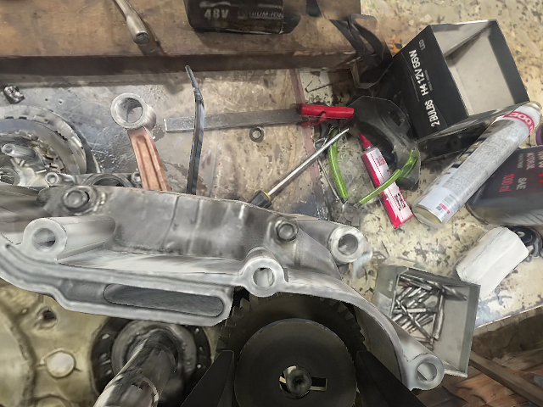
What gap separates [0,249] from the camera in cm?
7.0

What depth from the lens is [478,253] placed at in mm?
327

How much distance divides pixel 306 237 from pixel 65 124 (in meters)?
0.280

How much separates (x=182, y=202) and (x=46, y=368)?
0.085 m

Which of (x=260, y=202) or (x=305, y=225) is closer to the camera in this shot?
(x=305, y=225)

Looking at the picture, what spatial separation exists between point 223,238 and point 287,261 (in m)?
0.027

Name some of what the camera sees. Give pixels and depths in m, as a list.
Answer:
- dark disc [265,352]: 0.088 m
- dark curved cover [390,124]: 0.299 m
- file [242,119]: 0.291 m
- white rectangular block [473,264]: 0.319 m
- black carton [460,74]: 0.331 m
- white spray can [451,194]: 0.307 m

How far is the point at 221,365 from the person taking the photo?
7.8cm

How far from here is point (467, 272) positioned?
31.6cm

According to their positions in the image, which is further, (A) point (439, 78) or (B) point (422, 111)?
(B) point (422, 111)

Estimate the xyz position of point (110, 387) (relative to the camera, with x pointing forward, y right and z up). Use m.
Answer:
(0.080, -0.051, -0.058)

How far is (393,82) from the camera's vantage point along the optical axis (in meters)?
0.308

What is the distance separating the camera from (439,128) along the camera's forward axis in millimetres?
273

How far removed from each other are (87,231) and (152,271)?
28 millimetres

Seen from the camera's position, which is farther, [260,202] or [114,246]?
[260,202]

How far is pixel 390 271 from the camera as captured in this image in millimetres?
285

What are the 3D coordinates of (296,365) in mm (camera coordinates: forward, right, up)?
(88, 9, -56)

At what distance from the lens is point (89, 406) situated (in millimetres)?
102
